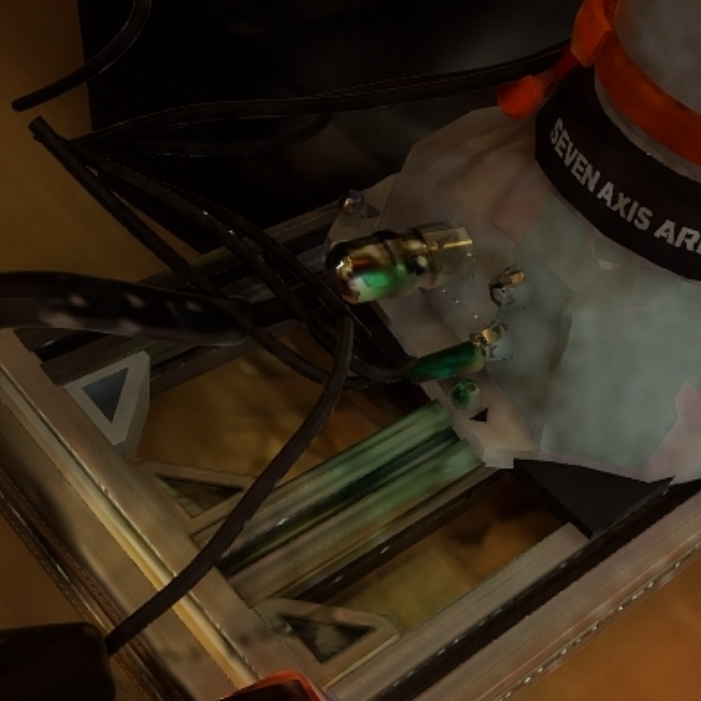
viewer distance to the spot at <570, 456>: 0.47 m
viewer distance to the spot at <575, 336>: 0.43 m
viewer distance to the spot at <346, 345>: 0.42 m
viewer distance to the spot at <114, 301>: 0.41 m
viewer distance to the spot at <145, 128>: 0.46 m
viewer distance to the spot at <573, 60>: 0.44 m
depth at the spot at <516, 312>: 0.46 m
